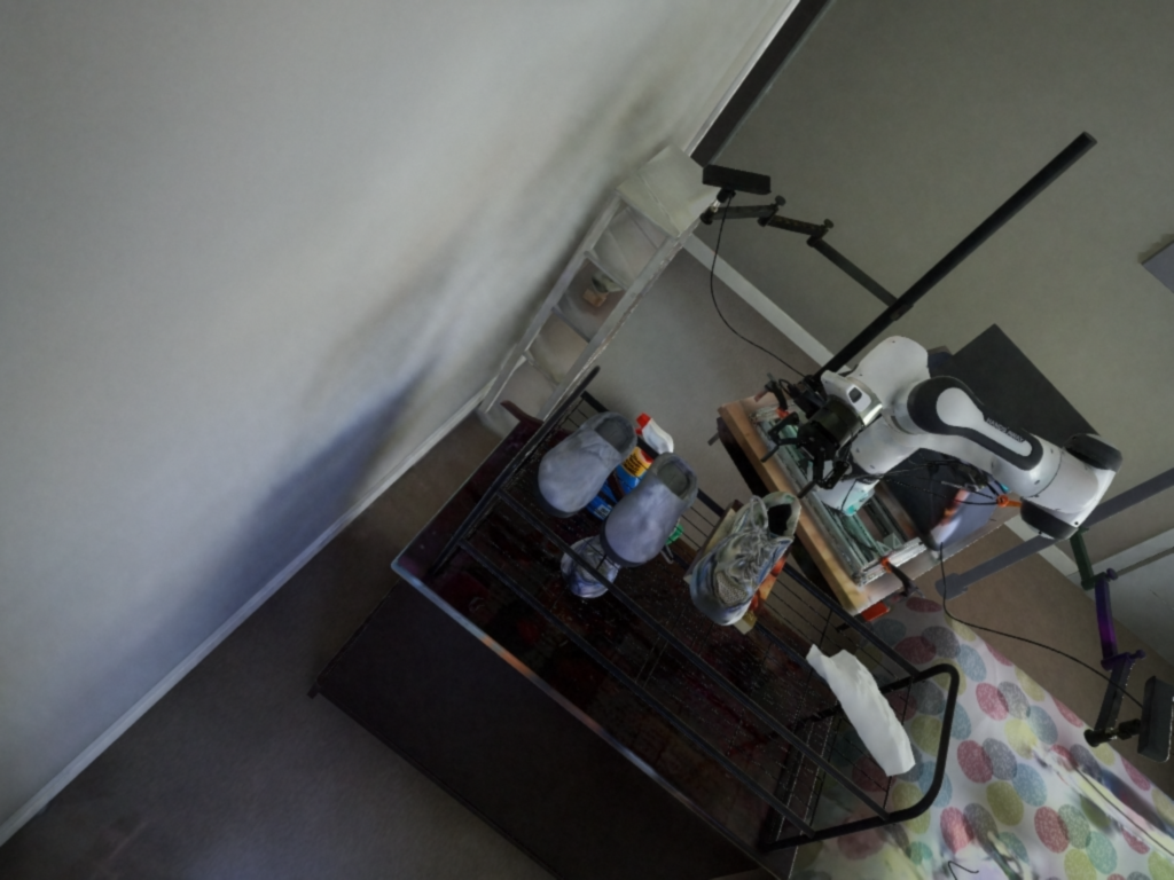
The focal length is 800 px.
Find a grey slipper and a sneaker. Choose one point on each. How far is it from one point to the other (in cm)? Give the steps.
Grey slipper: at (671, 486), depth ~ 134.4 cm
Sneaker: at (733, 581), depth ~ 123.6 cm
Offset across the image ~ 16.5 cm
Depth offset = 134.4 - 123.6 = 10.8 cm
Total distance = sqrt(offset across the image**2 + depth offset**2) = sqrt(16.5**2 + 10.8**2) = 19.7 cm
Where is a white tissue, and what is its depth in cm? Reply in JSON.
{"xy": [894, 756], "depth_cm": 127.6}
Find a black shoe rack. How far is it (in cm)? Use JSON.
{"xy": [777, 727], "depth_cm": 121.5}
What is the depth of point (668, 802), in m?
1.49
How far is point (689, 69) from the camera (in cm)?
182.2
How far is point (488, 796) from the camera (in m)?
1.85
